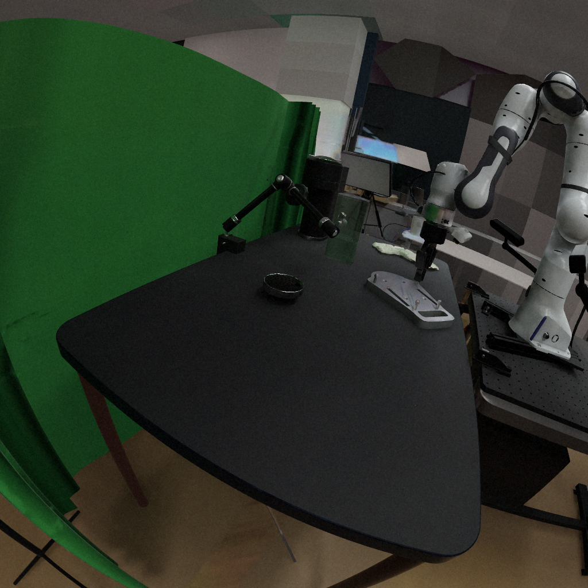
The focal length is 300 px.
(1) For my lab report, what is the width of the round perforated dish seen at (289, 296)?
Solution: Looks like 84 millimetres.
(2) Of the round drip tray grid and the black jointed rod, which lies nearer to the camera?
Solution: That's the round drip tray grid.
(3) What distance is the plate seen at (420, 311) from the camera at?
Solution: Its depth is about 694 millimetres.
